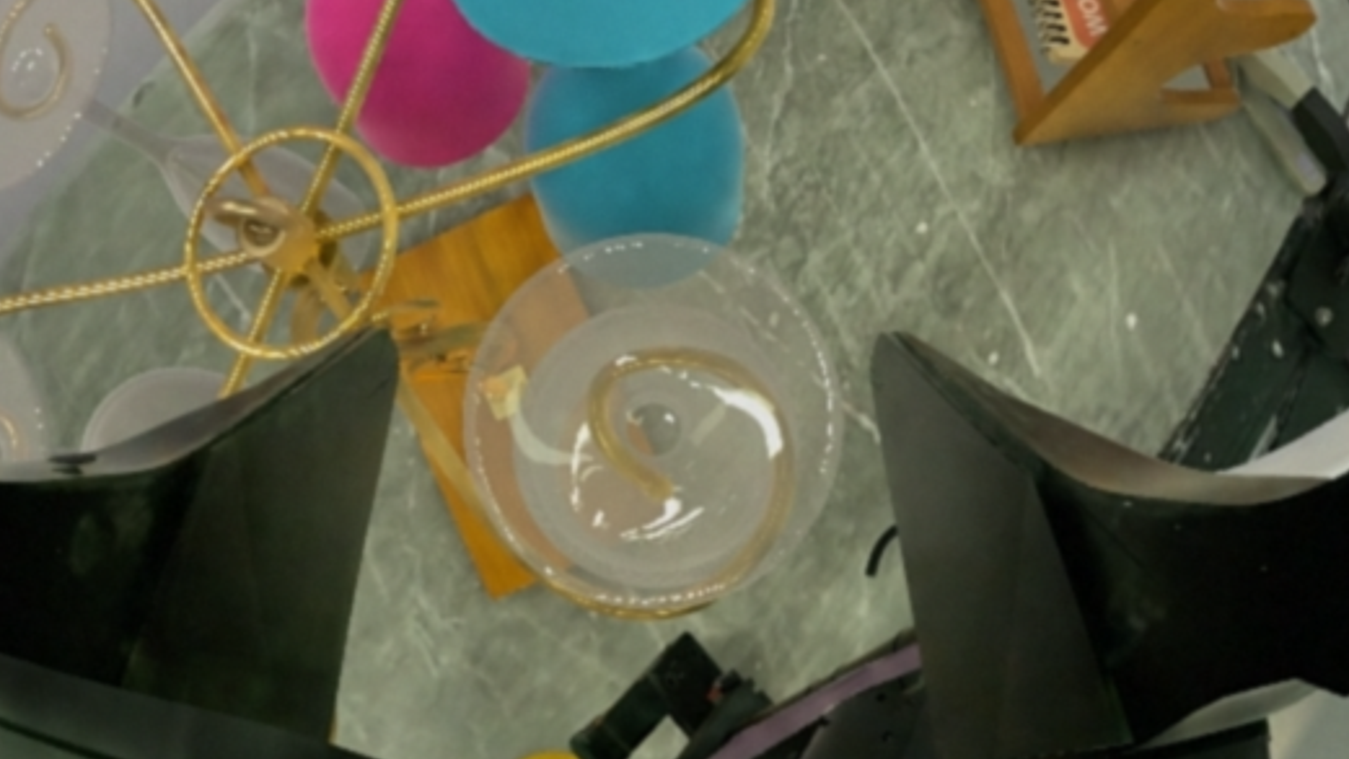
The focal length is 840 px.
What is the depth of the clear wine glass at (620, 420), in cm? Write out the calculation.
Real size ≈ 6.9 cm
Edges: (463, 420), (844, 420)
Apparent size = 844 - 463 = 381 px
Distance from the camera = focal length × real size / apparent size = 840 × 6.9 / 381 = 15.2 cm
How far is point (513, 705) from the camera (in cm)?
45.0
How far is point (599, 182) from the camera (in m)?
0.255
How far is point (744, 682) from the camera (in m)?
0.367
